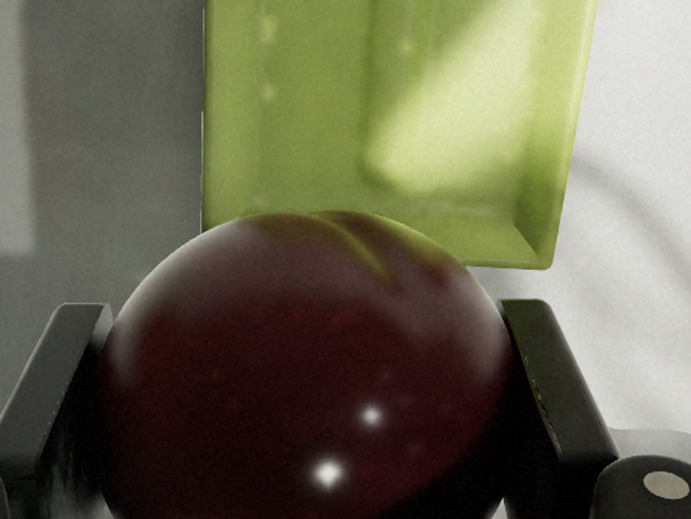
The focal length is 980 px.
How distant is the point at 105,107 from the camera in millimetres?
195

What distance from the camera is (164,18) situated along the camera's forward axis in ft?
0.617

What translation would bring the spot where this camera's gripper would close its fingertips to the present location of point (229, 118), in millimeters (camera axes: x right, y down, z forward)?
(-12, -33, 6)

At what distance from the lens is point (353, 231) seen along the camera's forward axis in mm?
115

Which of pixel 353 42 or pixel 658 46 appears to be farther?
pixel 658 46

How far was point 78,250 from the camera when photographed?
20.8 centimetres

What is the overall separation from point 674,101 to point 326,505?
13.0cm

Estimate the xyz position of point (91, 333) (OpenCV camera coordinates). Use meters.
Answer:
(-0.031, 0.009, 0.118)

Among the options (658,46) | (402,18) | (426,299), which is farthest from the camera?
(658,46)

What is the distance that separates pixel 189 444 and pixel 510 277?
123 mm

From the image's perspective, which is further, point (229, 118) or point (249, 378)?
point (229, 118)

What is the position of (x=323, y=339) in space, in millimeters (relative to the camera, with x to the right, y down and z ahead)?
(-2, 8, 100)

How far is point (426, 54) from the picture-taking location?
141 mm

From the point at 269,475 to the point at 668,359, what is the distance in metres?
0.144

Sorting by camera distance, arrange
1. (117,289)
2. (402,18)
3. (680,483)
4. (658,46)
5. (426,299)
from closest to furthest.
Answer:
(680,483) → (426,299) → (402,18) → (658,46) → (117,289)

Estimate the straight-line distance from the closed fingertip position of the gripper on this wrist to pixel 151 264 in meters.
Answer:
0.083

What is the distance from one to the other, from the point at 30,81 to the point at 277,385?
120mm

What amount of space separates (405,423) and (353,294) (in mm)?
14

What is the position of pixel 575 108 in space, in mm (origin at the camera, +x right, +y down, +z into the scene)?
(33, -21, 140)

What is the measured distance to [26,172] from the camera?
0.201m

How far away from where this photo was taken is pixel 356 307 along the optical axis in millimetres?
102

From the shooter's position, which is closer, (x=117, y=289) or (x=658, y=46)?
(x=658, y=46)

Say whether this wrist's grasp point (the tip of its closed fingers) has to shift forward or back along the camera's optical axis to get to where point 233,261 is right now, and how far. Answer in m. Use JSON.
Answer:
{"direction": "back", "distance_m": 0.029}

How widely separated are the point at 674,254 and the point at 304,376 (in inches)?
5.23

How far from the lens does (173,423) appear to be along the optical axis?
0.100 metres

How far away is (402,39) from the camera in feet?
0.455

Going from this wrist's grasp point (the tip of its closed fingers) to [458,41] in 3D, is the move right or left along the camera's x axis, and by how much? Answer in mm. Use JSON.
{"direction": "right", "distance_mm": 21}
